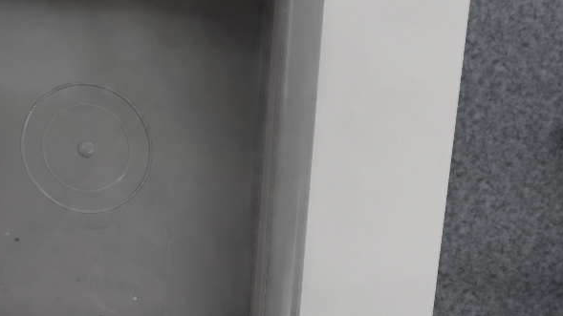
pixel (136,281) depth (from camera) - 28.3 centimetres
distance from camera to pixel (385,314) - 21.6 centimetres
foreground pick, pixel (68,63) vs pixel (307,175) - pixel (307,175)
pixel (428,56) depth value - 20.1 centimetres
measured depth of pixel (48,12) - 26.6 centimetres
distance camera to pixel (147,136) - 27.3 centimetres
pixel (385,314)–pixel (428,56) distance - 8.9 centimetres
